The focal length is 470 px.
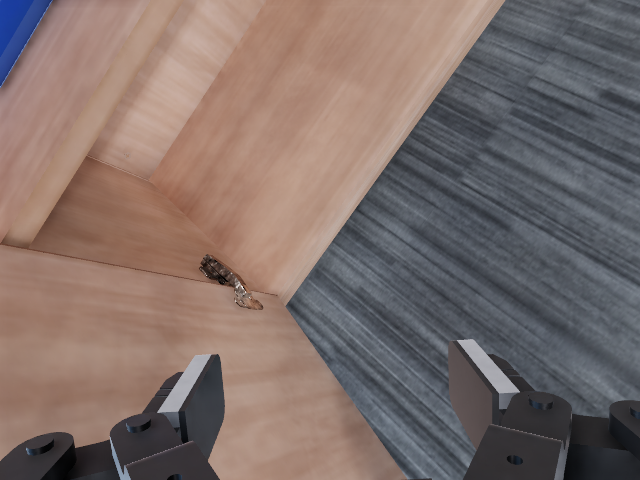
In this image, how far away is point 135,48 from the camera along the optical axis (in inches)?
15.21

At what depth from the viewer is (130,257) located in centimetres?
55.5

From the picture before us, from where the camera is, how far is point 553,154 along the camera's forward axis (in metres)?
0.67

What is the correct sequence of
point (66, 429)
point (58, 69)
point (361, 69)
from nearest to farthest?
point (66, 429) < point (58, 69) < point (361, 69)

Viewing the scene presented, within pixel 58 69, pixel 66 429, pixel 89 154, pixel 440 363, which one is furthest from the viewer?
pixel 89 154

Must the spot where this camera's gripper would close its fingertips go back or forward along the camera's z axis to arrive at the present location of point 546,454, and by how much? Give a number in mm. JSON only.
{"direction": "back", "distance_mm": 72}

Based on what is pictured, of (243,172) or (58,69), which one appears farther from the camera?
(243,172)

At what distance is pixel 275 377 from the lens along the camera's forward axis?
22.07 inches

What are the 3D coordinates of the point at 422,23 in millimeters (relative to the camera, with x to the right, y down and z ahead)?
(163, -344, 747)

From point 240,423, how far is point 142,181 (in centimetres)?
60.7

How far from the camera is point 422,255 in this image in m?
0.72

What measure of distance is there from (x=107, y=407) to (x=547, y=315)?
0.54 meters

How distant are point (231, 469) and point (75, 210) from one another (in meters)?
0.37

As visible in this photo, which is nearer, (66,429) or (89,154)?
(66,429)

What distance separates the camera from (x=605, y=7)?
0.68 m

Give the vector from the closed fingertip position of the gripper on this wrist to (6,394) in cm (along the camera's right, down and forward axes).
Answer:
(-20.0, 5.3, 14.3)

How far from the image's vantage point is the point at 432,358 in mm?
685

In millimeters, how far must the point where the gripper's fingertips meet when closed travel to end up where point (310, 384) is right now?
490

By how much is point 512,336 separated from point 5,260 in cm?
59.3

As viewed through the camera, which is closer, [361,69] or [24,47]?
[24,47]

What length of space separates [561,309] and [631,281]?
89 millimetres

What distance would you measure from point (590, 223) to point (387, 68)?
15.04 inches

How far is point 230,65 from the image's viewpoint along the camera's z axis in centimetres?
91.4

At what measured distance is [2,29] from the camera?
41.9cm

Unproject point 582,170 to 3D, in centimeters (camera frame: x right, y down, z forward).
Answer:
(36.1, -9.6, 64.7)

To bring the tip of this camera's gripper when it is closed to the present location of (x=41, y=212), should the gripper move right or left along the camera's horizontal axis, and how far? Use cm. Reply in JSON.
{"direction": "left", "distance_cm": 24.8}

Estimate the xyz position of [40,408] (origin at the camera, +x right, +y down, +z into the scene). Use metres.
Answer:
(-0.180, 0.108, 0.302)
